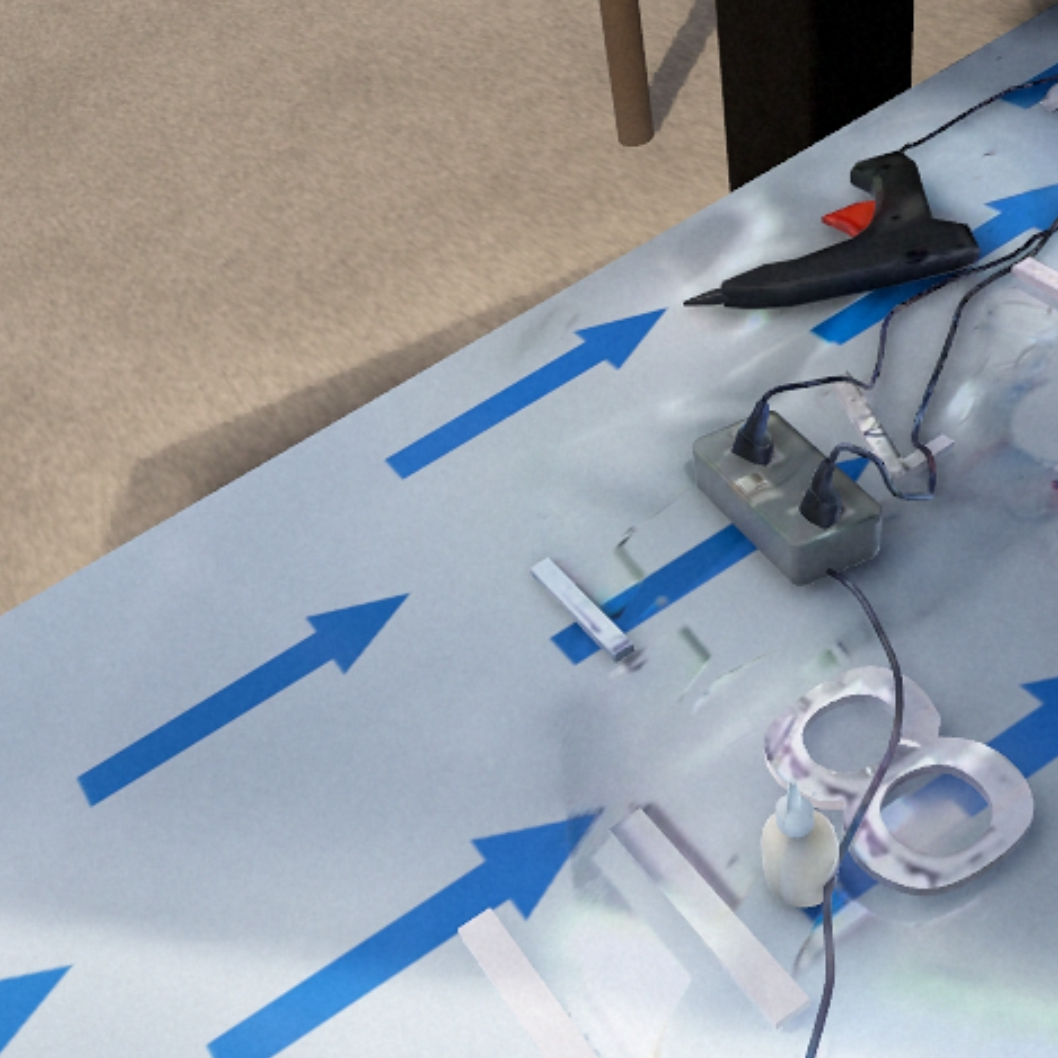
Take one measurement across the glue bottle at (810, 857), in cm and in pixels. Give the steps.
Real size: about 4.0 cm
Edges: (762, 861), (838, 856)
Size in the image = sqrt((838 - 762)^2 + (861 - 856)^2) = 76 px
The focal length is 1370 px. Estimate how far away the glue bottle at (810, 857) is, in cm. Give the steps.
Distance from the camera = focal length * real size / size in the image = 1370 * 4.0 / 76 = 72.1 cm
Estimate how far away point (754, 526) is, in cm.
94.3
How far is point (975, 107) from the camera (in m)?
1.222
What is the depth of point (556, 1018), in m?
0.766
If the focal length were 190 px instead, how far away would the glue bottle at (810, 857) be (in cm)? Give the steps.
Distance from the camera = focal length * real size / size in the image = 190 * 4.0 / 76 = 10.0 cm
